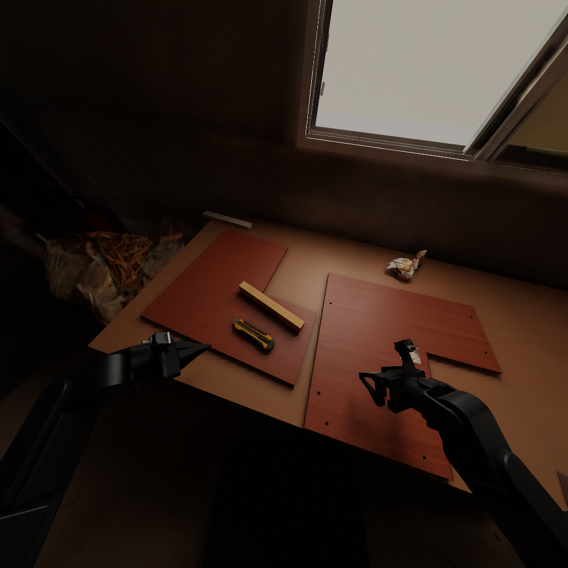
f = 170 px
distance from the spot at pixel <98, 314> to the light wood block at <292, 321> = 72.8 cm
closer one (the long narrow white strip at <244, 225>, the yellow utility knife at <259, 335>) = The yellow utility knife
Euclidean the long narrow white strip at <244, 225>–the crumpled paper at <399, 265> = 73.7 cm
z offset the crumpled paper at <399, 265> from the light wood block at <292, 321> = 17.6 cm
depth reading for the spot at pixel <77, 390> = 29.2 cm
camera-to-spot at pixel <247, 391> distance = 46.9 cm
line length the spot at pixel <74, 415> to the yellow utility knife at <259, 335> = 37.0 cm
